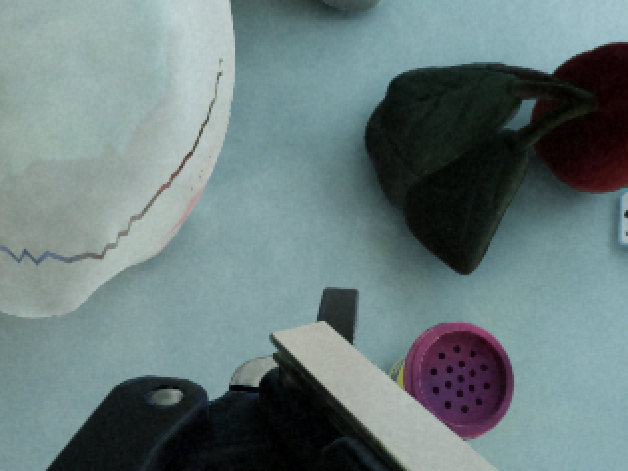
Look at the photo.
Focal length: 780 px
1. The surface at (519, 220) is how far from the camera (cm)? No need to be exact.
44 cm
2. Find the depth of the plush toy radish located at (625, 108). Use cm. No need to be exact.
39 cm
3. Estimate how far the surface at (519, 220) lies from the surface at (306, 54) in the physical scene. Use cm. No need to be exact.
15 cm
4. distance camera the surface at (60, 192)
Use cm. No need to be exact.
21 cm
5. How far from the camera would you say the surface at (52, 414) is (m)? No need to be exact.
0.35 m
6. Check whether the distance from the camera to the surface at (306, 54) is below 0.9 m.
yes
